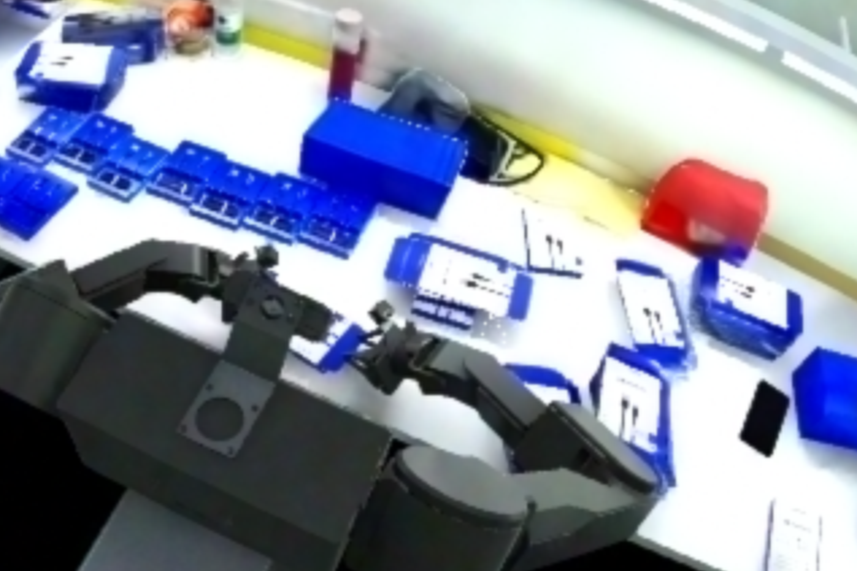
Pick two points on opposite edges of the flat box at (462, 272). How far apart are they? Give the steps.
True span ≈ 22.4 cm
Opposite edges: (407, 254), (532, 296)
Span in the image = sqrt((532 - 407)^2 + (296 - 254)^2) = 132 px
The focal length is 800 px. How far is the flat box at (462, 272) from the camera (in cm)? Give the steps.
Depth = focal length * true span / span in the image = 800 * 22.4 / 132 = 135.8 cm
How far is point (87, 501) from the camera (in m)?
1.863
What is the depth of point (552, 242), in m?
1.435
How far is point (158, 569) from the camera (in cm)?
68.4
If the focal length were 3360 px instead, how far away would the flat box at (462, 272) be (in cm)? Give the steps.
Depth = focal length * true span / span in the image = 3360 * 22.4 / 132 = 570.2 cm
